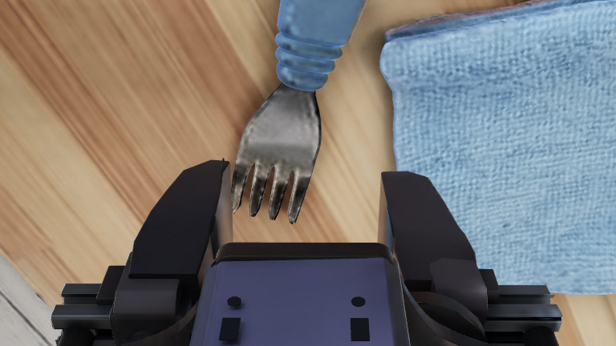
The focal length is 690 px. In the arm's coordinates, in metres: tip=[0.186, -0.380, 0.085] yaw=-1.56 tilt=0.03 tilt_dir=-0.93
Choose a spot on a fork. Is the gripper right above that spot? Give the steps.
Fork: pixel (288, 114)
Spot straight below the gripper: (302, 125)
Offset right in the image ≈ -0.005 m
Offset up in the image ≈ 0.004 m
Image right, in the arm's axes = (cos(yaw), sin(yaw)) = (cos(-1.56), sin(-1.56)) = (0.011, -1.000)
Image up, in the arm's axes = (-sin(yaw), cos(yaw)) = (1.000, 0.011)
Move = offset right × image right + offset up × image up = -0.005 × (0.011, -1.000) + 0.004 × (1.000, 0.011) = (0.004, 0.005) m
Target = tip + move = (0.186, -0.380) + (0.004, 0.005) = (0.190, -0.375) m
Distance to move = √(0.004² + 0.005²) = 0.006 m
Lined up (within 0.02 m)? 0.006 < 0.02, so yes
